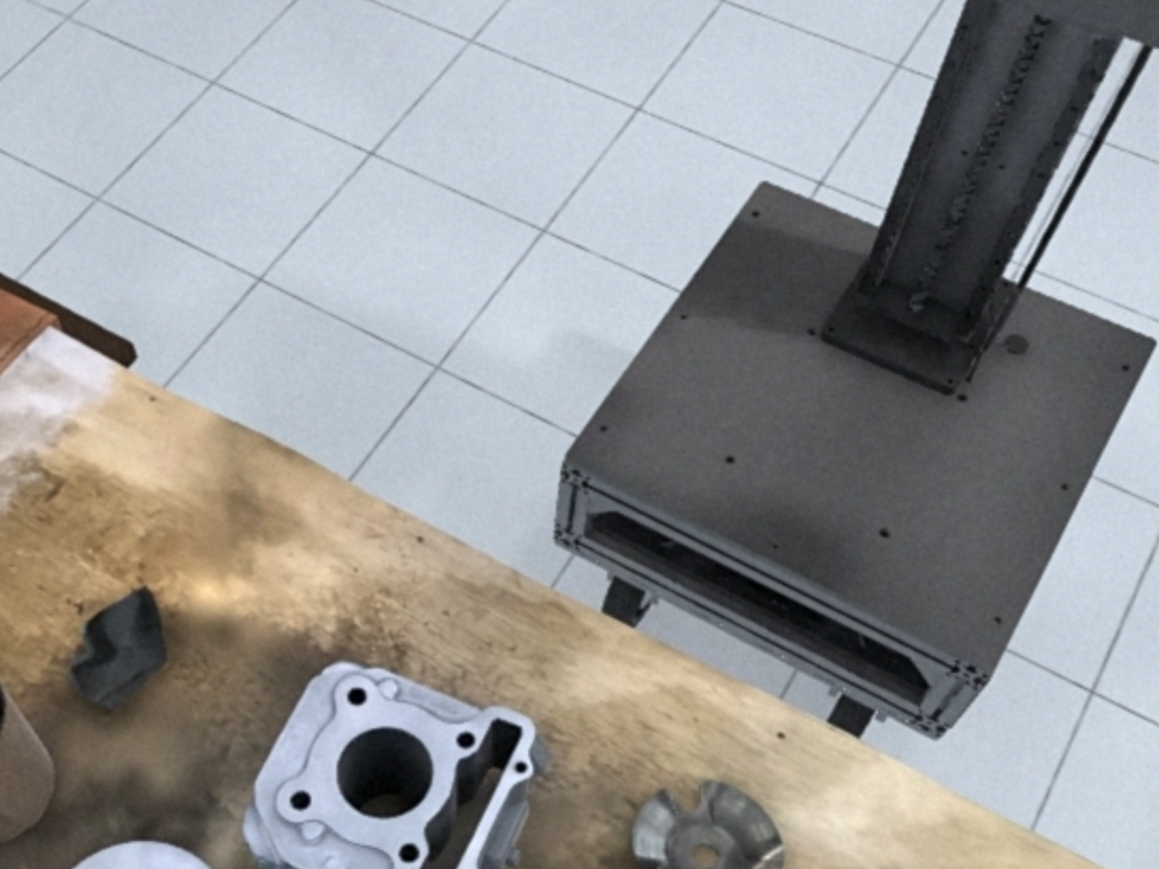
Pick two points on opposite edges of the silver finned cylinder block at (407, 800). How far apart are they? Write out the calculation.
Actual span ≈ 14.3 cm
Endpoints: (280, 735), (519, 859)
Span in the image = sqrt((519 - 280)^2 + (859 - 735)^2) = 269 px
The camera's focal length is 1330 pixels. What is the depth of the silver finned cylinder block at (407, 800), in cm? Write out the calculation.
Distance from the camera = focal length * actual span / span in the image = 1330 * 14.3 / 269 = 70.7 cm
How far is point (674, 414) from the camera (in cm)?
154.4
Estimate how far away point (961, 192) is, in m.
1.38
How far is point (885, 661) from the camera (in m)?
1.53
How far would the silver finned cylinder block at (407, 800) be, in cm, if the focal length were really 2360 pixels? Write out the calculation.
Distance from the camera = focal length * actual span / span in the image = 2360 * 14.3 / 269 = 125.5 cm
